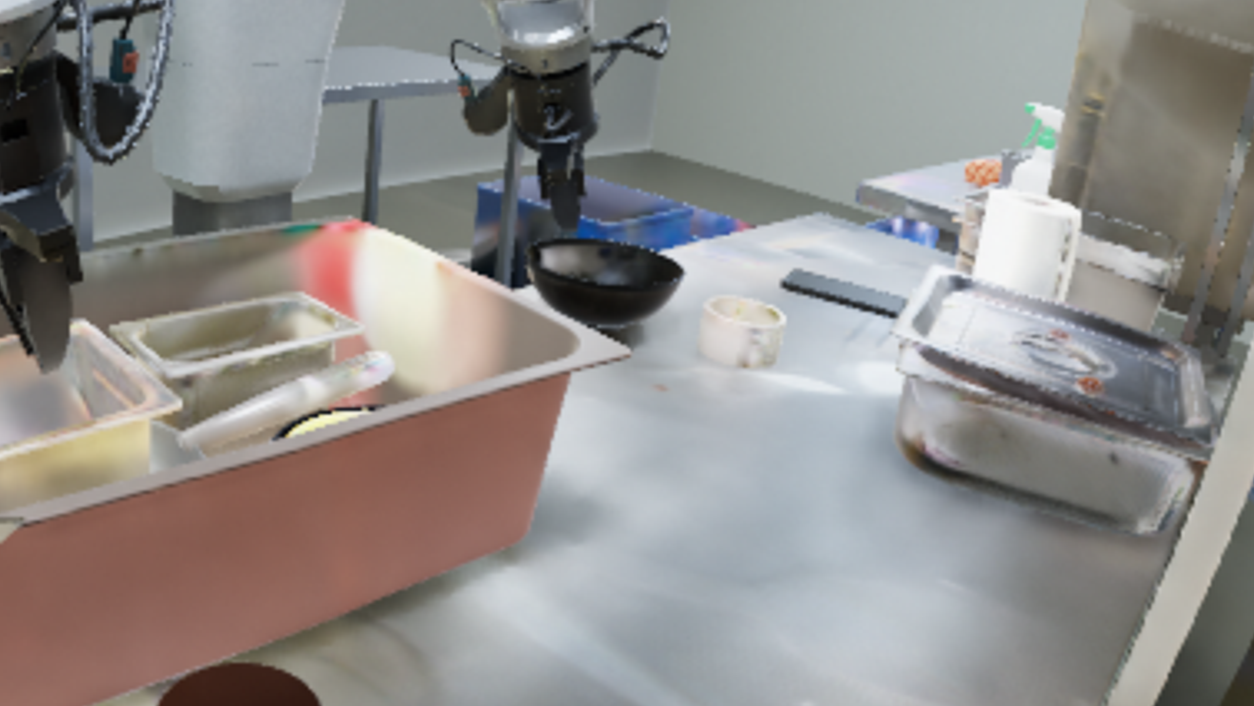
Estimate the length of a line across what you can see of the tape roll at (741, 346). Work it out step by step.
True span: about 8.8 cm
Opposite edges: (700, 324), (782, 340)
Apparent span = sqrt((782 - 700)^2 + (340 - 324)^2) = 84 px
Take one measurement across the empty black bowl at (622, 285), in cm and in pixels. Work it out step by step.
True span: about 15.0 cm
Opposite edges: (534, 285), (679, 285)
Apparent span = 679 - 534 = 145 px
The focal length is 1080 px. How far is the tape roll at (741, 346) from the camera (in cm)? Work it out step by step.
Depth = focal length * true span / apparent span = 1080 * 8.8 / 84 = 113.1 cm
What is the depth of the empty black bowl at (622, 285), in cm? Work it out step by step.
Depth = focal length * true span / apparent span = 1080 * 15.0 / 145 = 111.7 cm
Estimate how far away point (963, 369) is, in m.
1.029
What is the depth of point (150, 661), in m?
0.552
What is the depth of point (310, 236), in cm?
89.0
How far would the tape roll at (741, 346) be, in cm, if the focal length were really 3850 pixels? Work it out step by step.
Depth = focal length * true span / apparent span = 3850 * 8.8 / 84 = 403.3 cm
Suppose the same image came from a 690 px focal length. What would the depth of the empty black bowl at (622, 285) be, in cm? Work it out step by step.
Depth = focal length * true span / apparent span = 690 * 15.0 / 145 = 71.4 cm
